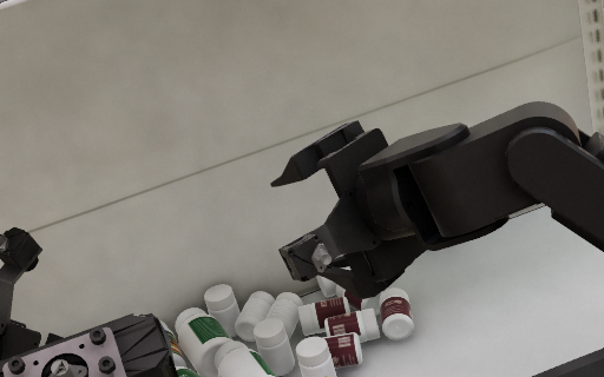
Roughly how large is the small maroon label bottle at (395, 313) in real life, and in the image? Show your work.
Physical span ≈ 4.8 cm
Edge pixels: (392, 294), (400, 339)
Span in the image = √((400 − 392)² + (339 − 294)²) = 46 px
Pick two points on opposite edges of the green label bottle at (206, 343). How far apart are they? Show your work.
Physical span ≈ 4.7 cm
Edge pixels: (188, 358), (225, 330)
Span in the image = √((225 − 188)² + (358 − 330)²) = 46 px
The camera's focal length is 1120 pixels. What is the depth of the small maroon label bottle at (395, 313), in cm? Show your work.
Distance = focal length × physical span / span in the image = 1120 × 4.8 / 46 = 116.9 cm
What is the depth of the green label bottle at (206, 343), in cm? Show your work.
Distance = focal length × physical span / span in the image = 1120 × 4.7 / 46 = 114.4 cm
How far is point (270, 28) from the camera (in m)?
1.148
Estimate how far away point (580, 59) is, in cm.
127.4
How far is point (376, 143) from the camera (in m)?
0.852
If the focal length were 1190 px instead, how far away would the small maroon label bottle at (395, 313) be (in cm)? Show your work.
Distance = focal length × physical span / span in the image = 1190 × 4.8 / 46 = 124.2 cm
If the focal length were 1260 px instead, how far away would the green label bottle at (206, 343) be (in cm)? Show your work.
Distance = focal length × physical span / span in the image = 1260 × 4.7 / 46 = 128.7 cm
